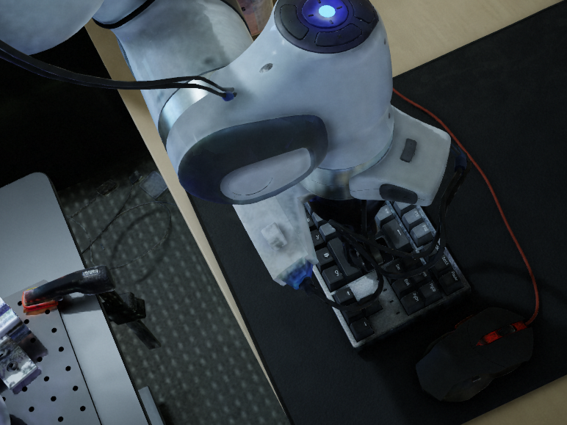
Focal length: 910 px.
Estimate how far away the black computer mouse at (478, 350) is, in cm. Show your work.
Actual span: about 12.1 cm
Opposite edges: (421, 388), (524, 321)
Apparent span = sqrt((524 - 421)^2 + (388 - 321)^2) = 123 px
Distance = focal length * actual span / apparent span = 910 * 12.1 / 123 = 89.5 cm
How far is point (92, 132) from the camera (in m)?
1.90
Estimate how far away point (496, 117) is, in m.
1.02
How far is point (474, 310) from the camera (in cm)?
92.4
